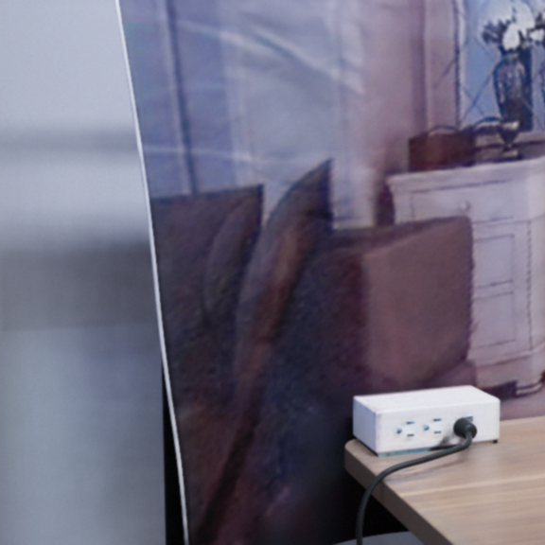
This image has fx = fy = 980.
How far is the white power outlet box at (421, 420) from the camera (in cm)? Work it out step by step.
Actual size: about 15.5 cm
Edge pixels: (353, 427), (499, 413)
Size in pixels = sqrt((499 - 353)^2 + (427 - 413)^2) = 147 px
Distance from the camera = focal length * actual size / size in pixels = 980 * 15.5 / 147 = 103.3 cm
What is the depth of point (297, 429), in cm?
102.8
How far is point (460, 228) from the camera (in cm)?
105.3
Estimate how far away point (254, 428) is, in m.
0.999
